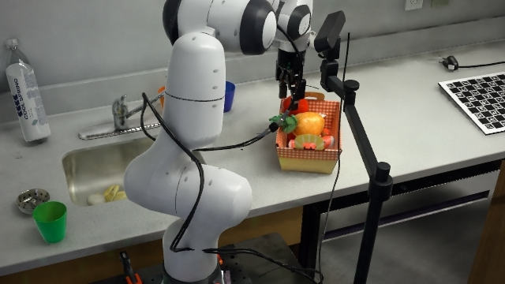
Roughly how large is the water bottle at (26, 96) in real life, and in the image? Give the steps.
Actual size ≈ 27.7 cm
Edges: (12, 45), (38, 139)
Size in the image = √((38 - 12)² + (139 - 45)²) = 98 px
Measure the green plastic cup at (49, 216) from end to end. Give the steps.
Actual size ≈ 9.9 cm
Edges: (49, 201), (49, 242)
Size in the image = 242 - 201 = 41 px
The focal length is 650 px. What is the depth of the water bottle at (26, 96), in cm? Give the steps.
Depth = focal length · actual size / size in the image = 650 · 27.7 / 98 = 183.7 cm
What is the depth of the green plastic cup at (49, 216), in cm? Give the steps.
Depth = focal length · actual size / size in the image = 650 · 9.9 / 41 = 157.0 cm
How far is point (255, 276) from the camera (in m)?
1.579
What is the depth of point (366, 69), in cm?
234.6
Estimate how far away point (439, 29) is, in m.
2.428
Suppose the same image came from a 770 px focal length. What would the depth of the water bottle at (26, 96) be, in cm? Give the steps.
Depth = focal length · actual size / size in the image = 770 · 27.7 / 98 = 217.6 cm
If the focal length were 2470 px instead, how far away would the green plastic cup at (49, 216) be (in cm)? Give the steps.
Depth = focal length · actual size / size in the image = 2470 · 9.9 / 41 = 596.4 cm
